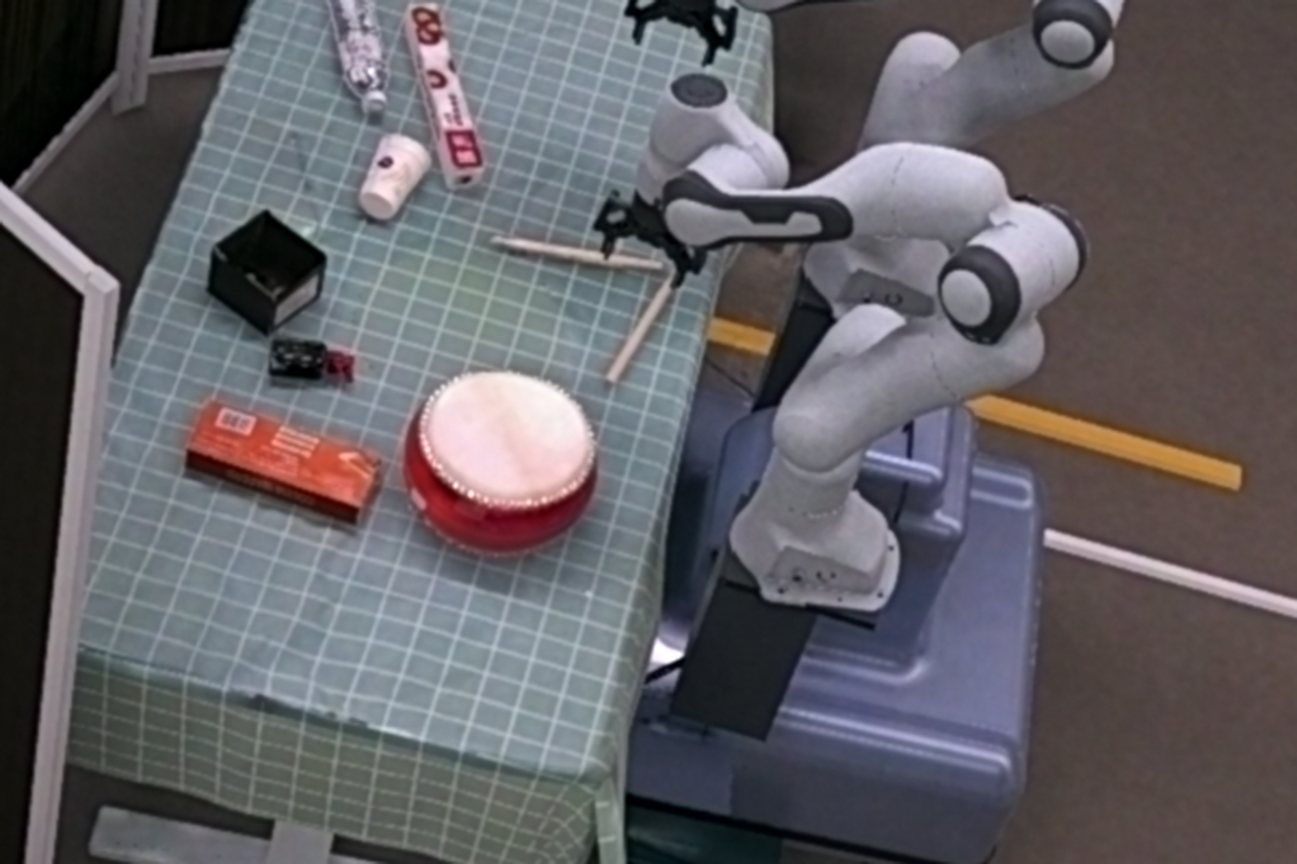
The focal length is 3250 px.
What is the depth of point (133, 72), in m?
5.276
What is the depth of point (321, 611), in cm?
399.1
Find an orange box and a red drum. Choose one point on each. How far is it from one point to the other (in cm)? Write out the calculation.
Orange box: pixel (282, 462), depth ≈ 405.8 cm
Red drum: pixel (460, 466), depth ≈ 402.1 cm
Difference in the image plane ≈ 22.8 cm
Depth difference = 405.8 − 402.1 = 3.7 cm
Total distance = √(difference in the image plane² + depth difference²) = √(22.8² + 3.7²) = 23.1 cm
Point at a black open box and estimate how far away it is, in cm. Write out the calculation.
Location: (260, 243)
Opposite edges: (220, 238), (308, 305)
Apparent span = √((308 − 220)² + (305 − 238)²) = 111 px
Physical span ≈ 14.5 cm
Depth = focal length × physical span / apparent span = 3250 × 14.5 / 111 = 424.5 cm
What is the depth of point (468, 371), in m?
4.282
